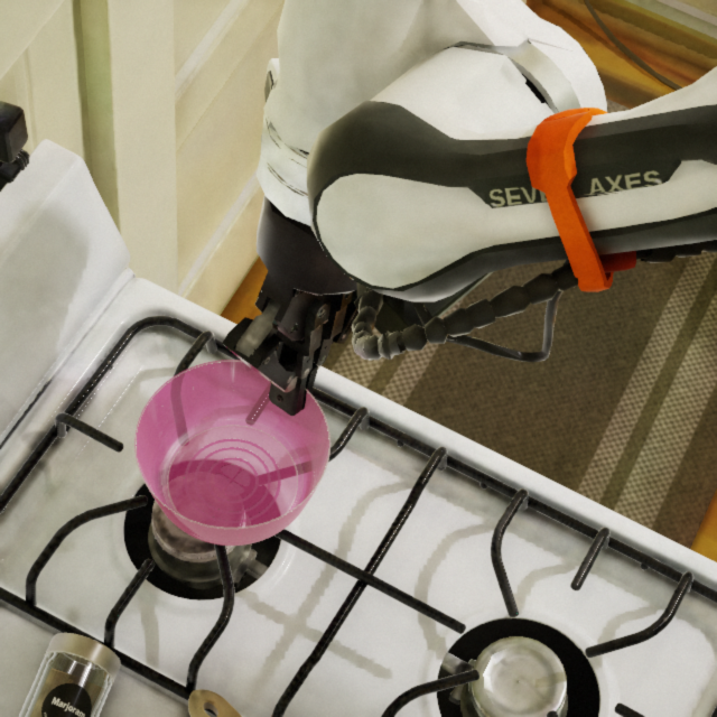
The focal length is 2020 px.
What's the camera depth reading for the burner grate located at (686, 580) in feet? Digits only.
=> 4.1
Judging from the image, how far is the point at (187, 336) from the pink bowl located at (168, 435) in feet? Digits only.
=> 0.4
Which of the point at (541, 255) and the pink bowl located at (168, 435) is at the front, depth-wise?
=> point at (541, 255)
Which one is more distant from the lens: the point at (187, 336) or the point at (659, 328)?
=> point at (659, 328)
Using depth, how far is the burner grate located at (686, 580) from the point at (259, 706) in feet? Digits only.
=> 0.9
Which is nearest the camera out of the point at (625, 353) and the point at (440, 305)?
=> point at (440, 305)
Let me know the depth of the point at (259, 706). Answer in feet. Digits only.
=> 4.1
